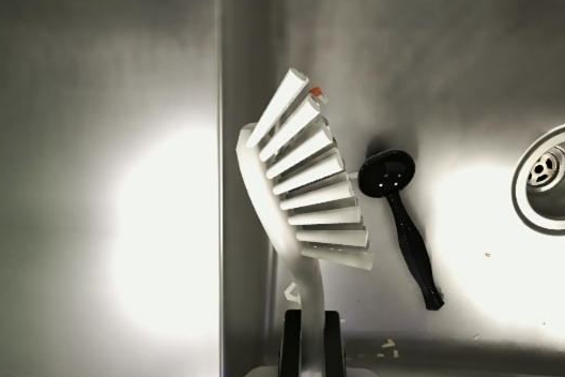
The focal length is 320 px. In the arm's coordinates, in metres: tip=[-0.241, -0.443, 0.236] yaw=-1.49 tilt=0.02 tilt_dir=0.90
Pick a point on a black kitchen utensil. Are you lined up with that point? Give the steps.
Black kitchen utensil: pixel (392, 178)
Going straight down, the gripper lands at: (314, 187)
Offset right in the image ≈ 0.079 m
Offset up in the image ≈ 0.011 m
Image right, in the arm's axes = (cos(yaw), sin(yaw)) = (cos(-1.49), sin(-1.49)) = (0.081, -0.997)
Image up, in the arm's axes = (-sin(yaw), cos(yaw)) = (0.997, 0.081)
Move = offset right · image right + offset up · image up = 0.079 · (0.081, -0.997) + 0.011 · (0.997, 0.081) = (0.017, -0.078) m
New position = tip + move = (-0.241, -0.443) + (0.017, -0.078) = (-0.224, -0.521) m
Distance to move = √(0.017² + (-0.078)²) = 0.080 m
Lined up (within 0.02 m)? 0.080 ≥ 0.02, so no
